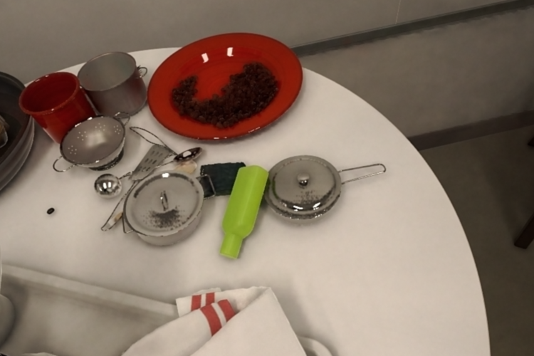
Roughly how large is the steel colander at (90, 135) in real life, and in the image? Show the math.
True span ≈ 8.2 cm
Edges: (90, 117), (92, 169)
Apparent span = √((92 − 90)² + (169 − 117)²) = 52 px
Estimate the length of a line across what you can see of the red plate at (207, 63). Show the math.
True span ≈ 25.8 cm
Edges: (148, 105), (302, 67)
Apparent span = √((302 − 148)² + (105 − 67)²) = 159 px
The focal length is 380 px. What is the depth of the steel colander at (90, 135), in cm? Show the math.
Depth = focal length × true span / apparent span = 380 × 8.2 / 52 = 59.9 cm
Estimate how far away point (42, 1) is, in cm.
75.7
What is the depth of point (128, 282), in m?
0.472
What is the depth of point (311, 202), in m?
0.471
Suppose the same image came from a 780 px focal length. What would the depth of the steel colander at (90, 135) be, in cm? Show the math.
Depth = focal length × true span / apparent span = 780 × 8.2 / 52 = 123.0 cm
